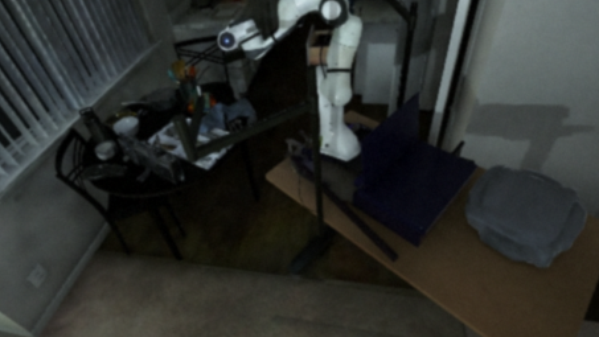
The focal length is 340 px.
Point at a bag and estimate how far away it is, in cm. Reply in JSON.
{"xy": [519, 209], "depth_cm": 122.4}
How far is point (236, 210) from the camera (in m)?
2.553
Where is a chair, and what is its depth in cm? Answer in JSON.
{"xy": [120, 208], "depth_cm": 210.0}
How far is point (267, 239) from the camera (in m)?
2.326
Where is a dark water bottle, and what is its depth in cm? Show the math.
Pixel: (87, 120)
Edges: (84, 108), (103, 141)
Size in pixels = √((103 − 84)² + (141 − 108)²) = 38 px
Physical size ≈ 23.3 cm
Distance from the camera = focal length × physical size ÷ size in pixels = 340 × 23.3 ÷ 38 = 208.5 cm
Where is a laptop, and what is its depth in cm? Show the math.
Pixel: (402, 188)
Edges: (375, 127), (444, 209)
Size in pixels = √((444 − 375)² + (209 − 127)²) = 107 px
Physical size ≈ 39.3 cm
Distance from the camera = focal length × physical size ÷ size in pixels = 340 × 39.3 ÷ 107 = 124.9 cm
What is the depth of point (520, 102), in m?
1.700
